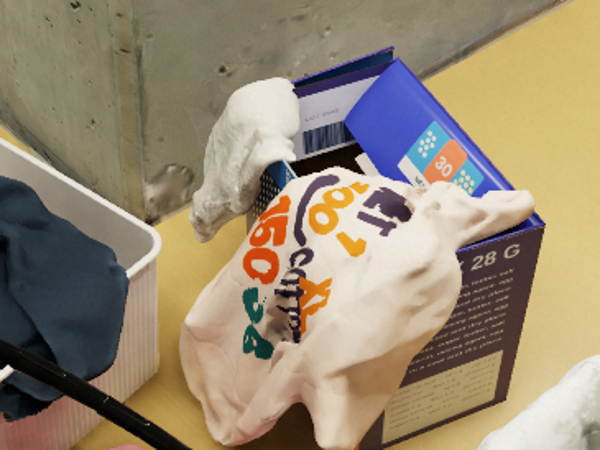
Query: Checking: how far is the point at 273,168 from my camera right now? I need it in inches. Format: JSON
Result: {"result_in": 44.7}
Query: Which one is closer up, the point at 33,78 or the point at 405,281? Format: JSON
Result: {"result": "point at 405,281"}
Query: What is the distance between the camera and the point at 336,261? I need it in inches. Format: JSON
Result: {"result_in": 39.4}
